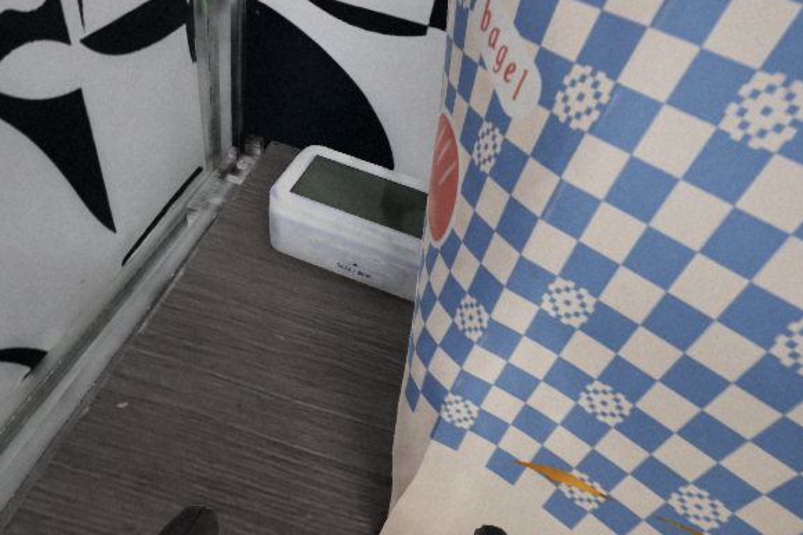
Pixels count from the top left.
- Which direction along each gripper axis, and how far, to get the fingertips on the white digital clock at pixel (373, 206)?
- Left 0.010 meters, down 0.024 meters and forward 0.260 meters
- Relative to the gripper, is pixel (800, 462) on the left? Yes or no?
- No
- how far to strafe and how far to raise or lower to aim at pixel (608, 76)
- Right 0.055 meters and up 0.075 meters
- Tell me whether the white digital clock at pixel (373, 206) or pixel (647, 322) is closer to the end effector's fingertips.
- Pixel (647, 322)
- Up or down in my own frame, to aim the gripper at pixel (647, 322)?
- Up
